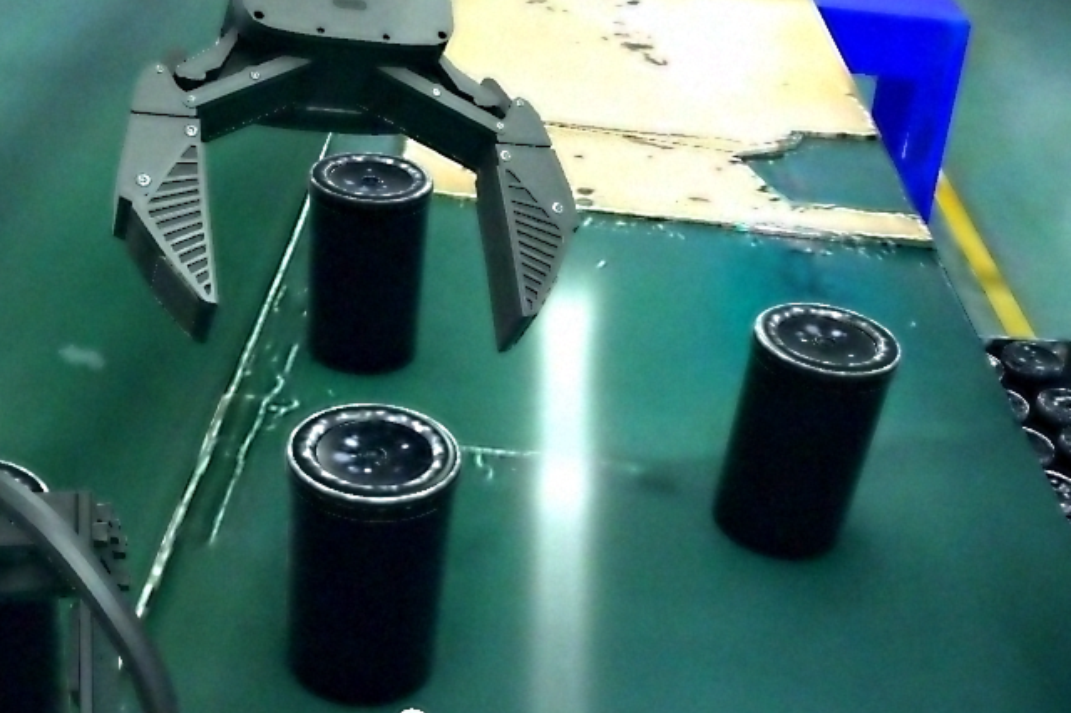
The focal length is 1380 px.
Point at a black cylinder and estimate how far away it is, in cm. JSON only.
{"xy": [810, 484], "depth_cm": 59.8}
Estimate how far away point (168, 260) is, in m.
0.454
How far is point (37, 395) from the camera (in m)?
0.686
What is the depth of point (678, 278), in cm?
85.1
